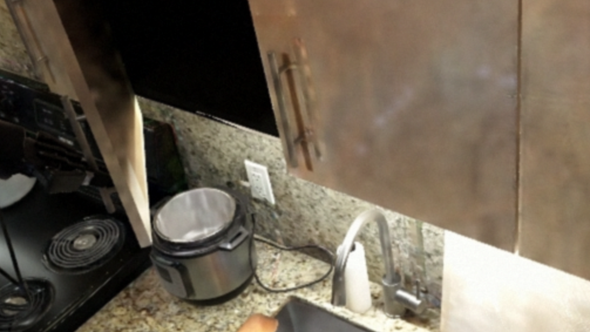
What's the as-the-crow-flies distance from the cooking pot located at (202,219) to the faucet spout located at (353,229) (meters)? A rough figure will do. Answer in JSON. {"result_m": 0.6}
Which is nearer to us in this shot, the cooking pot located at (202,219) or the faucet spout located at (353,229)? Answer in JSON. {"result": "faucet spout"}
Is point (583,319) more than 0.5 metres from where the picture was taken? Answer in JSON. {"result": true}
Please estimate how far point (327,60) lies from point (517,136). Report lengths in meters. A rough figure will do. Answer in JSON. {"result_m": 0.3}
